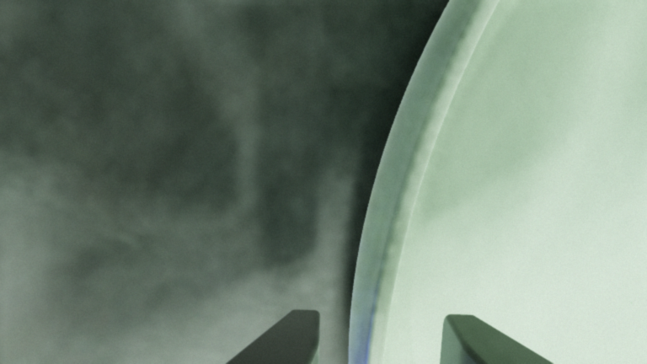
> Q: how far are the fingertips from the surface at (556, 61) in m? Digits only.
0.070
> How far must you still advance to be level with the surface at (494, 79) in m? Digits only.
0.039
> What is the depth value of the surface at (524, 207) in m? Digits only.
0.153
